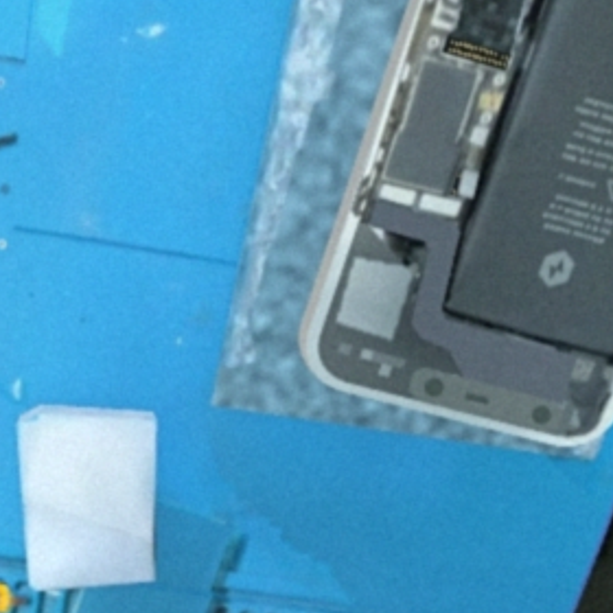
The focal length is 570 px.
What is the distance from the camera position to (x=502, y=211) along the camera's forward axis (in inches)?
5.15

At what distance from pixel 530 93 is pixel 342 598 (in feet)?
0.42

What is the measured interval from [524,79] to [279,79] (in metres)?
0.05

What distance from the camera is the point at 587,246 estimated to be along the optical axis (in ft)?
0.45

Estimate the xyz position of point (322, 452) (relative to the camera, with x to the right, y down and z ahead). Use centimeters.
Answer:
(0.2, 3.5, 14.9)

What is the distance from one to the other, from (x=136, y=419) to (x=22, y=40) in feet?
0.29

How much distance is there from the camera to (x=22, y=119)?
109mm

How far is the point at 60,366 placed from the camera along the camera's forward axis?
0.13 metres

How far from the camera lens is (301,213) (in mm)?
129

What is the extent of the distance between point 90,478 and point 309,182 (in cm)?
8.5

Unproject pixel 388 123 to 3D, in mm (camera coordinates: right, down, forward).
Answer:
(14, -37, 120)

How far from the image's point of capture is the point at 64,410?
0.415 feet

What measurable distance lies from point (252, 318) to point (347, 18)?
0.216 feet

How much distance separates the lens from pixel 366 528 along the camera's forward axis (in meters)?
0.16

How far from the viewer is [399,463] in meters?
0.15

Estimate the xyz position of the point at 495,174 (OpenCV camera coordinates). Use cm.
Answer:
(3.5, -2.7, 12.8)

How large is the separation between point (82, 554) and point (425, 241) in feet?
0.36

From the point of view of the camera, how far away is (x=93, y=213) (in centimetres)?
11.9
